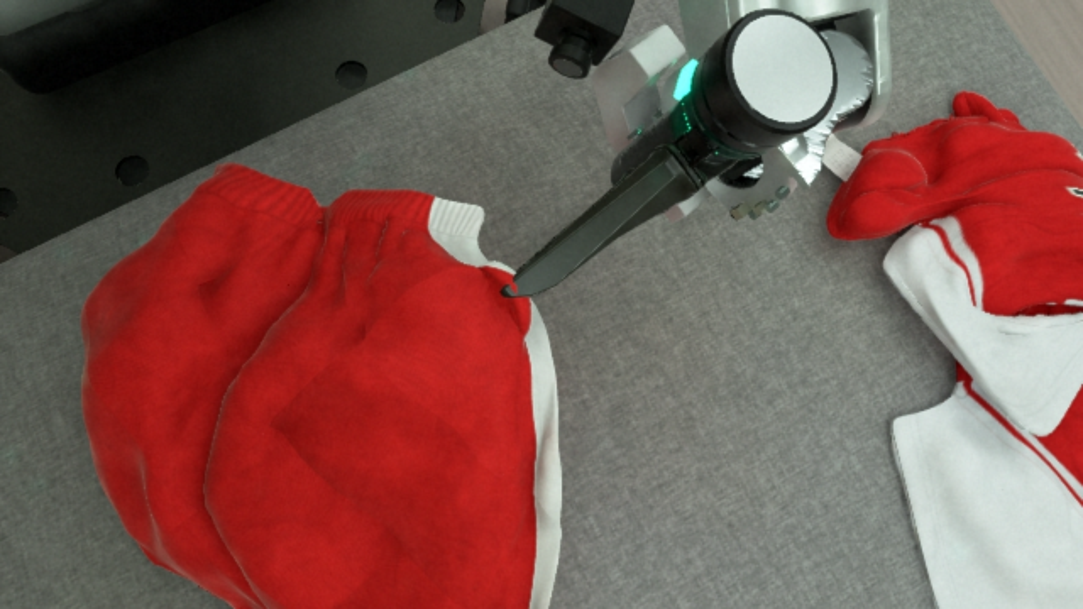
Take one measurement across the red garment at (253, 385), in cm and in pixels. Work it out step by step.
Physical span: about 20.6 cm
Opposite edges: (81, 385), (556, 385)
Span in the image = 556 - 81 = 475 px
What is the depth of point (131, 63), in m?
0.707
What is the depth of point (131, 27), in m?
0.659
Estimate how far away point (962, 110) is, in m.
0.523
